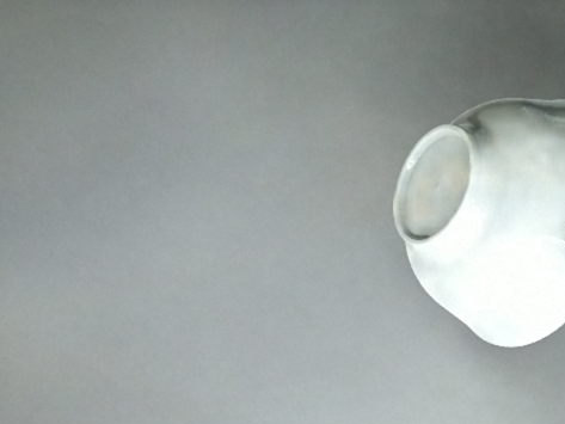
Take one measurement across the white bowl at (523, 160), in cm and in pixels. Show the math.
Real size ≈ 11.8 cm
Opposite edges: (508, 97), (508, 346)
Size in the image = 346 - 97 = 249 px
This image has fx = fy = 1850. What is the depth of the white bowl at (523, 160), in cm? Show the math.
Distance = focal length × real size / size in the image = 1850 × 11.8 / 249 = 87.7 cm
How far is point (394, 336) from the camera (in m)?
0.940
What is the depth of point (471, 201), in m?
0.846
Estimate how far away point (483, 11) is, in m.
1.085
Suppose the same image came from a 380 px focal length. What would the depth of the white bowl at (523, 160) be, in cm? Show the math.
Distance = focal length × real size / size in the image = 380 × 11.8 / 249 = 18.0 cm
